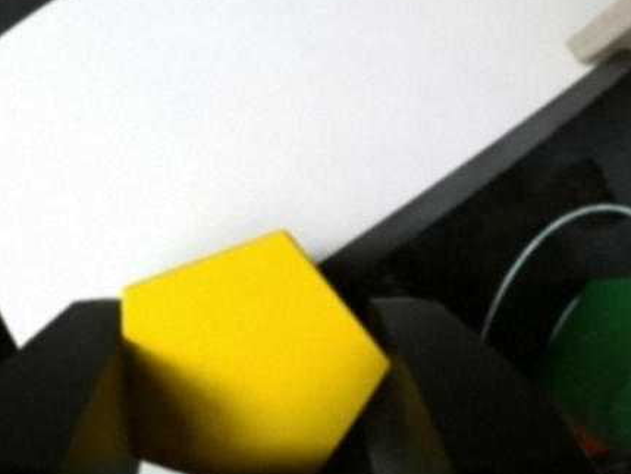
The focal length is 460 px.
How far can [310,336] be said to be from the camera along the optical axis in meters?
0.063

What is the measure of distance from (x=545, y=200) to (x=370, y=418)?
0.089 meters

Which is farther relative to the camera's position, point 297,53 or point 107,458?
point 297,53

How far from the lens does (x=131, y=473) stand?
60 millimetres

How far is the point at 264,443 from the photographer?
6.0 cm

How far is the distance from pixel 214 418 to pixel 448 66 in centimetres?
11.7

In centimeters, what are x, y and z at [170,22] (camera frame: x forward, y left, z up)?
(11.9, 4.1, 6.3)

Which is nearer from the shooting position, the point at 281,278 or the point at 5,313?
the point at 281,278

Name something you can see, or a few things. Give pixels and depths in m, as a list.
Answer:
- yellow block (260, 374): 0.061 m

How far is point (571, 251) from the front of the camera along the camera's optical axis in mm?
125

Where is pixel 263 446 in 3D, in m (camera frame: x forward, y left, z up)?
(0.060, 0.007, -0.030)

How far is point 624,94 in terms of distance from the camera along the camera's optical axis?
0.135 meters

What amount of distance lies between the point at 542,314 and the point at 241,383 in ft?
0.321

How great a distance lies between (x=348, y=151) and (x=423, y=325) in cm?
6.6

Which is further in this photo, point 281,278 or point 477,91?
point 477,91

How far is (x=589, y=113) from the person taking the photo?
0.132m

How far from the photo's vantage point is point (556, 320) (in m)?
0.123

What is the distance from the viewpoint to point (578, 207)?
127mm
